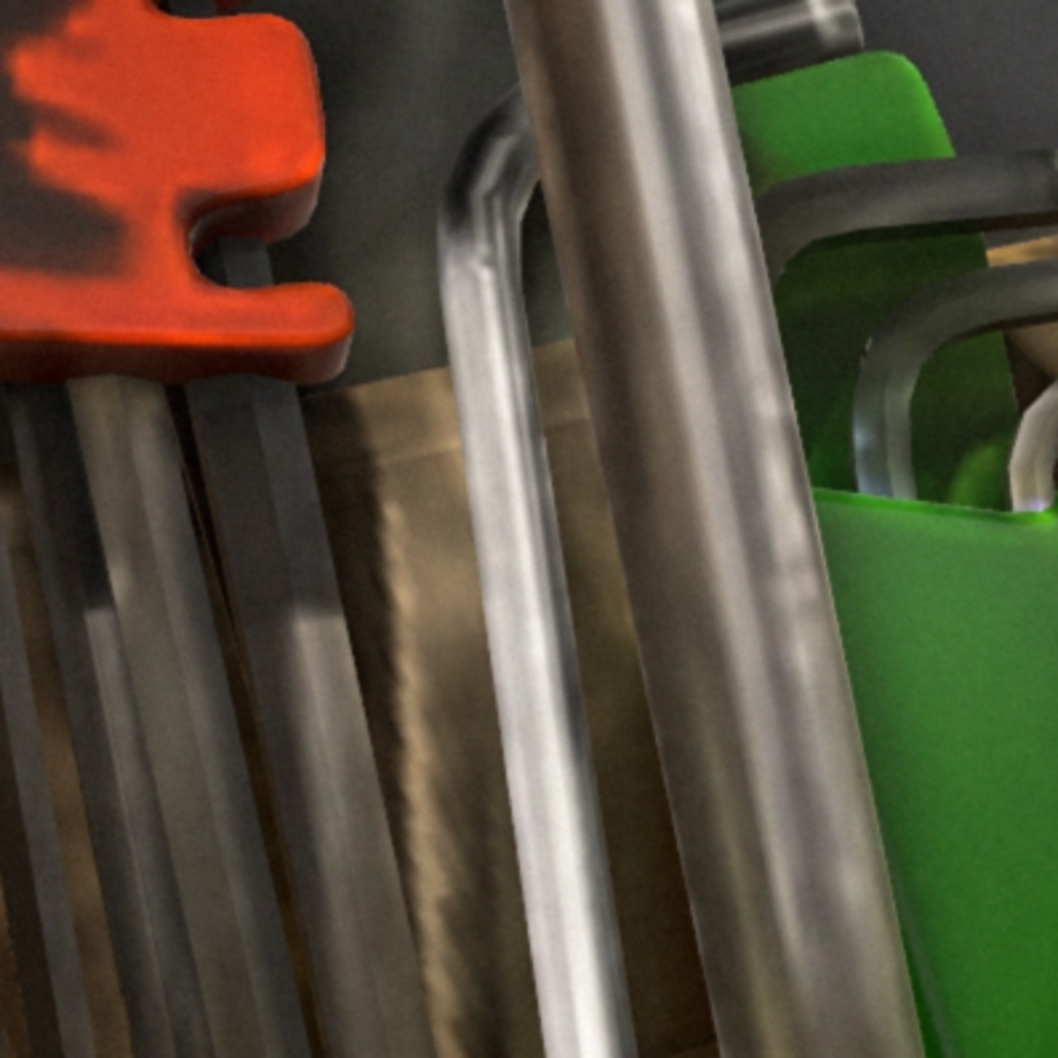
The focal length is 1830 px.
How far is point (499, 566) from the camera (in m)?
0.15
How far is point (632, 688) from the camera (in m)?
0.18
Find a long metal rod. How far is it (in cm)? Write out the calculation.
Position in the image: (715, 374)
Opposite edges: (639, 659), (836, 618)
Span in pixels = sqrt((836 - 639)^2 + (659 - 618)^2) = 201 px
Actual span: about 1.3 cm
Depth = focal length * actual span / span in pixels = 1830 * 1.3 / 201 = 11.8 cm
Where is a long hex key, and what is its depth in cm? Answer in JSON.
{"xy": [534, 608], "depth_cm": 14.7}
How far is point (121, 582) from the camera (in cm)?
11.1
